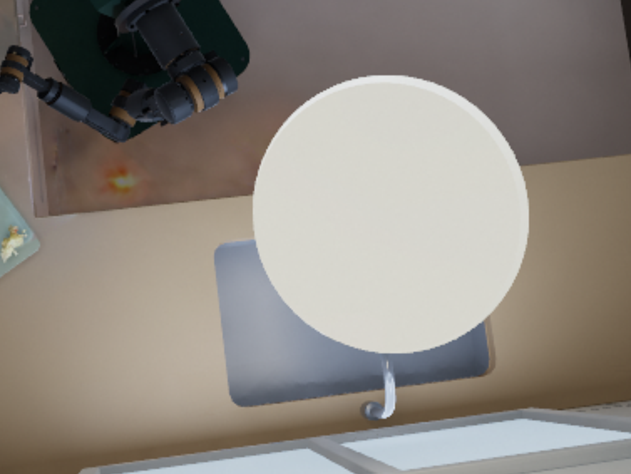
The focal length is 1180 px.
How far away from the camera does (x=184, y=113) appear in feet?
8.116

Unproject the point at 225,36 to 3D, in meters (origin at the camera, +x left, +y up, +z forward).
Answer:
(0.266, 0.588, 3.440)

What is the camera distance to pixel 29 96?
3.323 m

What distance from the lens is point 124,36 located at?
10.667 ft

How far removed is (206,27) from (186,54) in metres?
0.971

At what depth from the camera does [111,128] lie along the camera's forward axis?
277.1 centimetres

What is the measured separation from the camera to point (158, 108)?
8.307ft

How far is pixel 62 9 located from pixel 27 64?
2.727 feet

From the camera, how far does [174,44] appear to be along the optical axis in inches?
97.44

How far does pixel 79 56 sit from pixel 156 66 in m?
0.222

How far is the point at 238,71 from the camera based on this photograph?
3.434 meters

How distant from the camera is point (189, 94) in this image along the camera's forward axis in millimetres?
2473

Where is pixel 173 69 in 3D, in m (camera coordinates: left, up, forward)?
(0.302, 0.354, 2.489)

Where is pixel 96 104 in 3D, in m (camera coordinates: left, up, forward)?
(0.629, 0.379, 3.372)

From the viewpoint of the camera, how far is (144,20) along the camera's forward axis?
2484 millimetres
